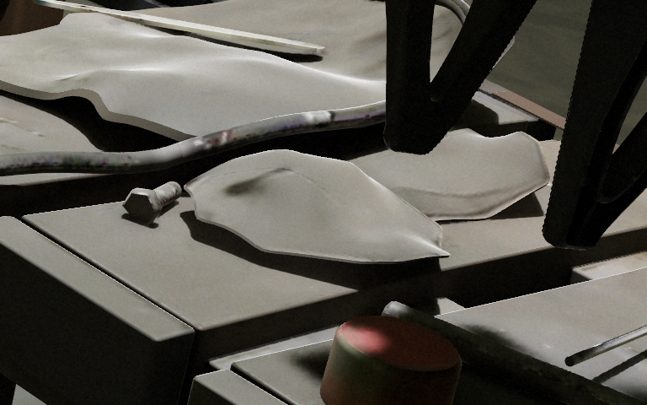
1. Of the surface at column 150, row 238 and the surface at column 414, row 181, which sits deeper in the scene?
the surface at column 414, row 181
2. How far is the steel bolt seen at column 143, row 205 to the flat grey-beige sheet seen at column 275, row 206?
36 mm
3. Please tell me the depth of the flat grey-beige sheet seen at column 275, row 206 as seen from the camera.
495 mm
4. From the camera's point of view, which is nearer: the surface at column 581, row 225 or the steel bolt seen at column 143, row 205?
the surface at column 581, row 225
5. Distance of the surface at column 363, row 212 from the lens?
510 mm
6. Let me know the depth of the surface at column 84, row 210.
491 mm
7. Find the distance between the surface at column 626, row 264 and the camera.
584 mm
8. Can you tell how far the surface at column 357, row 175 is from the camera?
519 mm
